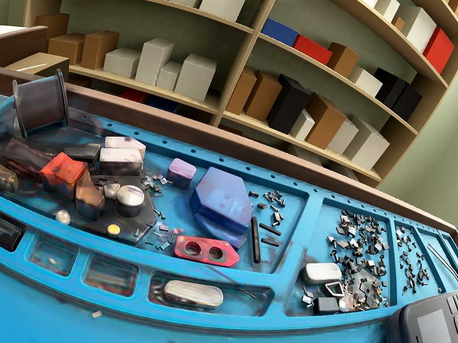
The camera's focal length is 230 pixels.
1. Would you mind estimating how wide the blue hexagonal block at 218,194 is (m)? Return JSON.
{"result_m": 0.025}
